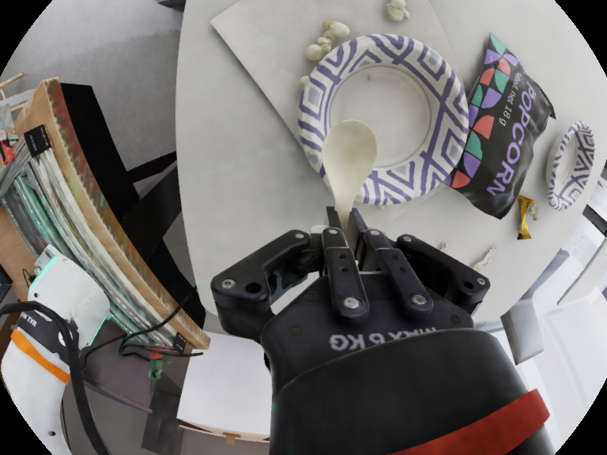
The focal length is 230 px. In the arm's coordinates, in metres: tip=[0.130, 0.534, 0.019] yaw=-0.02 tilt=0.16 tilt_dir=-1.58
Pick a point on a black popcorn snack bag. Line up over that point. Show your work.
Black popcorn snack bag: pixel (501, 158)
Where the gripper would land: (329, 179)
Offset right in the image ≈ 0.158 m
Offset up in the image ≈ 0.063 m
Image right, in the arm's axes = (cos(yaw), sin(yaw)) = (cos(-0.02), sin(-0.02)) = (1.000, -0.020)
Image up, in the arm's axes = (-sin(yaw), cos(yaw)) = (0.020, 1.000)
Move = offset right × image right + offset up × image up = 0.158 × (1.000, -0.020) + 0.063 × (0.020, 1.000) = (0.159, 0.060) m
Target = tip + move = (0.130, 0.534) + (0.159, 0.060) = (0.289, 0.594) m
Distance to move = √(0.159² + 0.060²) = 0.170 m
Lined up already (within 0.02 m)? 0.170 ≥ 0.02, so no
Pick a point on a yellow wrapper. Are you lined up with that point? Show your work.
Yellow wrapper: pixel (522, 204)
Where the gripper would land: (329, 179)
Offset right in the image ≈ 0.294 m
Offset up in the image ≈ 0.002 m
Image right, in the arm's axes = (cos(yaw), sin(yaw)) = (cos(-0.02), sin(-0.02)) = (1.000, -0.020)
Image up, in the arm's axes = (-sin(yaw), cos(yaw)) = (0.020, 1.000)
Move = offset right × image right + offset up × image up = 0.294 × (1.000, -0.020) + 0.002 × (0.020, 1.000) = (0.294, -0.004) m
Target = tip + move = (0.130, 0.534) + (0.294, -0.004) = (0.424, 0.530) m
Distance to move = √(0.294² + (-0.004)²) = 0.294 m
Lined up (within 0.02 m)? 0.294 ≥ 0.02, so no
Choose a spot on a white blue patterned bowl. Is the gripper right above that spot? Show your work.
White blue patterned bowl: pixel (558, 174)
Where the gripper would land: (329, 179)
Offset right in the image ≈ 0.384 m
Offset up in the image ≈ 0.063 m
Image right, in the arm's axes = (cos(yaw), sin(yaw)) = (cos(-0.02), sin(-0.02)) = (1.000, -0.020)
Image up, in the arm's axes = (-sin(yaw), cos(yaw)) = (0.020, 1.000)
Move = offset right × image right + offset up × image up = 0.384 × (1.000, -0.020) + 0.063 × (0.020, 1.000) = (0.385, 0.055) m
Target = tip + move = (0.130, 0.534) + (0.385, 0.055) = (0.515, 0.589) m
Distance to move = √(0.385² + 0.055²) = 0.389 m
Lined up (within 0.02 m)? 0.389 ≥ 0.02, so no
